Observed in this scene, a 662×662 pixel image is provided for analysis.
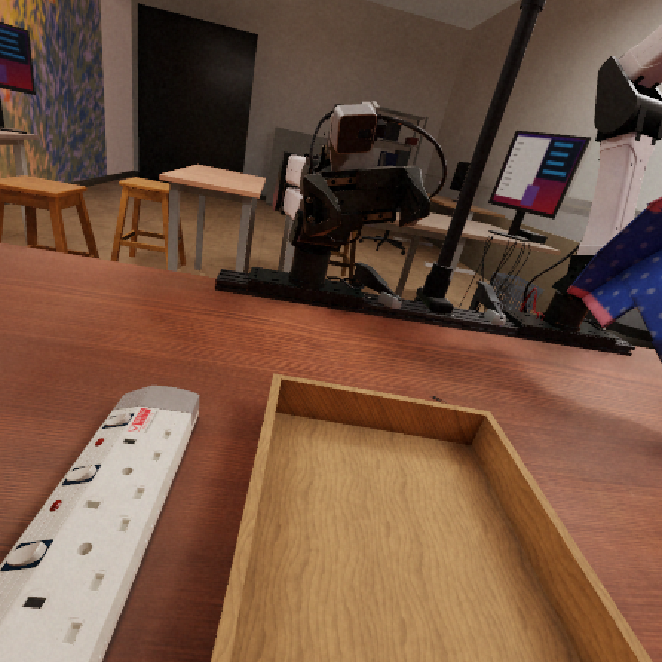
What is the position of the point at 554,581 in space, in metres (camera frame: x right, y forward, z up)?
(0.147, 0.257, -0.165)

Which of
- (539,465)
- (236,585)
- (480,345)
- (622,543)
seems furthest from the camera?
(480,345)

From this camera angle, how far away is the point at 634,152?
632 mm

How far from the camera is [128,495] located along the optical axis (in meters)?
0.228

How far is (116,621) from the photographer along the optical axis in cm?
18.7

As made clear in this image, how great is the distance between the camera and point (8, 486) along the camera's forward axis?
0.241m

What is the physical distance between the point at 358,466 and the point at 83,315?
15.14 inches

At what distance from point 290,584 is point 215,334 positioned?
32.6 cm

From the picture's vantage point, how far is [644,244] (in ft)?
1.736

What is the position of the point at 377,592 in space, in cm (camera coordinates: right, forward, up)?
(2.8, 23.4, -16.2)

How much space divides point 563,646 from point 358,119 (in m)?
0.450

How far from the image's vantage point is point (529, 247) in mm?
2159

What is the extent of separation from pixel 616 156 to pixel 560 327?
296 millimetres

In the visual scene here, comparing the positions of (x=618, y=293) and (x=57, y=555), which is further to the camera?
(x=618, y=293)

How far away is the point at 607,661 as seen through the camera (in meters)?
0.212

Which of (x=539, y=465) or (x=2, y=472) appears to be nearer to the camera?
(x=2, y=472)

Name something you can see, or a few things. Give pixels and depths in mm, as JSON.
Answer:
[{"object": "switch", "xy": [18, 557], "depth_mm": 187}, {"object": "white power strip", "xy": [2, 640], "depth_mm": 155}]

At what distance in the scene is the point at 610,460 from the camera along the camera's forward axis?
1.405 feet
